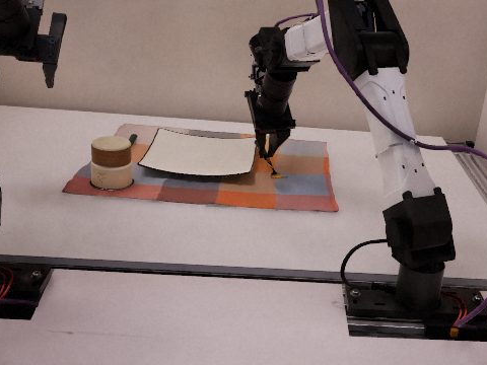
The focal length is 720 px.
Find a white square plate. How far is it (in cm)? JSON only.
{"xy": [196, 160], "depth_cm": 145.7}
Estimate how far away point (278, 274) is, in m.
1.107
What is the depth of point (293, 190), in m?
1.382
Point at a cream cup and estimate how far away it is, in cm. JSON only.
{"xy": [112, 175], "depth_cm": 128.9}
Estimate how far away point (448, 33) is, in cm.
169.9
